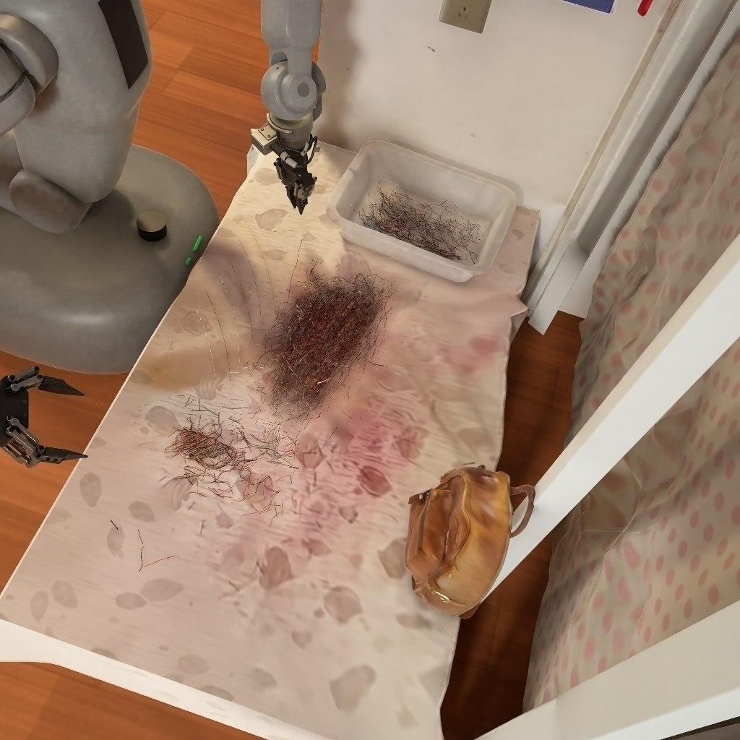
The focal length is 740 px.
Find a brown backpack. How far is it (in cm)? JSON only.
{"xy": [465, 517], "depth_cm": 107.1}
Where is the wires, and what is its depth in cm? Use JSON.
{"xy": [393, 235], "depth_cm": 157.8}
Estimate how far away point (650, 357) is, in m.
0.735
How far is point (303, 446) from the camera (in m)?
1.300
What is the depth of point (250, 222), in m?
1.563
